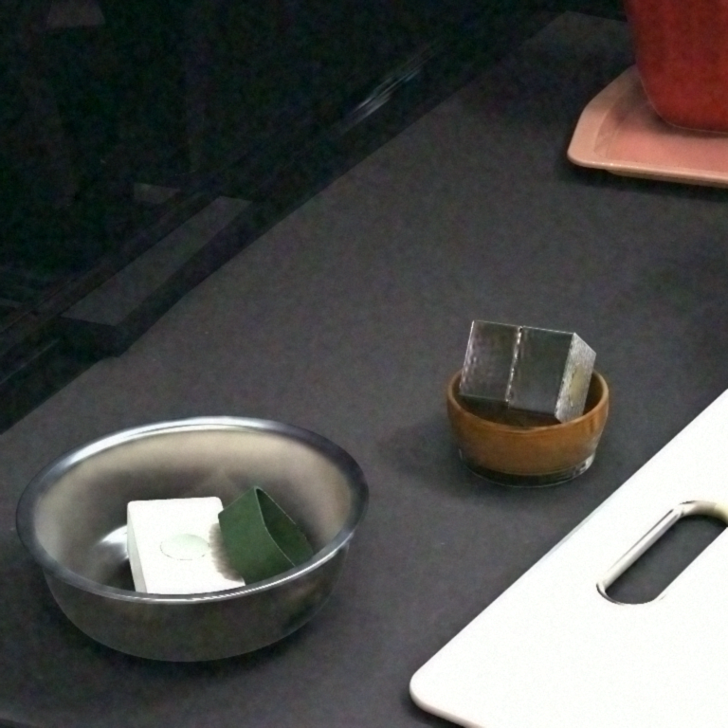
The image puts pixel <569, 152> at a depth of 123.3 cm.
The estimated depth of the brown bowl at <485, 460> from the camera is 97.0 cm.
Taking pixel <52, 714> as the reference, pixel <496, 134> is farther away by 44.0 cm.
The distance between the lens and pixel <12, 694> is 86.0 cm.
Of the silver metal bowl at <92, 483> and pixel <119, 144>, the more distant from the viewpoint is pixel <119, 144>.
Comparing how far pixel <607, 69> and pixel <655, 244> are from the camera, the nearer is pixel <655, 244>.
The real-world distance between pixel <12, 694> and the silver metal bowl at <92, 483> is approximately 9.9 cm.
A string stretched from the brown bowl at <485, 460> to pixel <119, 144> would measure 26.2 cm.
